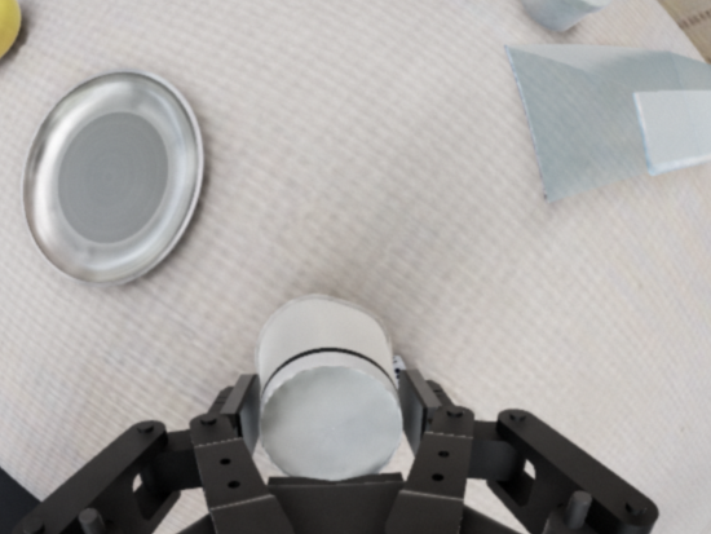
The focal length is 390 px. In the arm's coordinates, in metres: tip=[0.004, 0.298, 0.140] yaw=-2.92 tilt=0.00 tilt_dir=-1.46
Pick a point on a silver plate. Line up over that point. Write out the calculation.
Silver plate: at (123, 216)
Where the gripper would land: (327, 336)
Offset right in the picture ≈ -0.126 m
Offset up in the picture ≈ 0.081 m
Picture right, in the arm's axes = (cos(yaw), sin(yaw)) = (cos(-2.92), sin(-2.92)) = (-0.976, -0.220)
Picture up, in the arm's axes = (-sin(yaw), cos(yaw)) = (0.220, -0.976)
Move = offset right * picture right + offset up * picture up = -0.126 * (-0.976, -0.220) + 0.081 * (0.220, -0.976) = (0.141, -0.051) m
Target = tip + move = (0.004, 0.298) + (0.141, -0.051) = (0.145, 0.247) m
Distance to move = sqrt(0.141^2 + (-0.051)^2) = 0.150 m
Already lined up (within 0.02 m)? 0.150 >= 0.02, so no
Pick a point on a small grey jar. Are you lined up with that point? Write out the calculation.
Small grey jar: at (553, 17)
Where the gripper would land: (327, 336)
Offset right in the picture ≈ 0.153 m
Offset up in the picture ≈ 0.216 m
Picture right, in the arm's axes = (cos(yaw), sin(yaw)) = (cos(-2.92), sin(-2.92)) = (-0.976, -0.220)
Picture up, in the arm's axes = (-sin(yaw), cos(yaw)) = (0.220, -0.976)
Move = offset right * picture right + offset up * picture up = 0.153 * (-0.976, -0.220) + 0.216 * (0.220, -0.976) = (-0.102, -0.244) m
Target = tip + move = (0.004, 0.298) + (-0.102, -0.244) = (-0.098, 0.054) m
Distance to move = sqrt((-0.102)^2 + (-0.244)^2) = 0.264 m
Lined up (within 0.02 m)? 0.264 >= 0.02, so no
